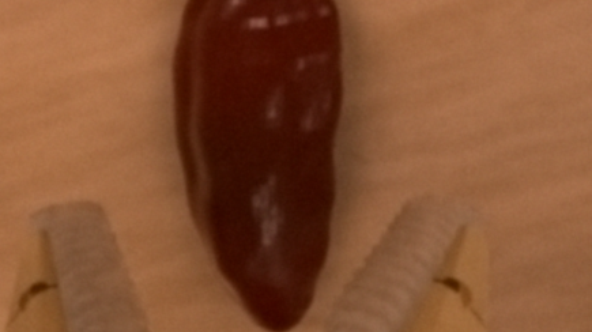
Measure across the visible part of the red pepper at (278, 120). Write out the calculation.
Actual size ~ 5.2 cm
Edges: (172, 120), (340, 120)
Apparent size = 340 - 172 = 168 px
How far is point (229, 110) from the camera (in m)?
0.20
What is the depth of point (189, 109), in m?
0.21
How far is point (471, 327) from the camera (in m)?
0.12
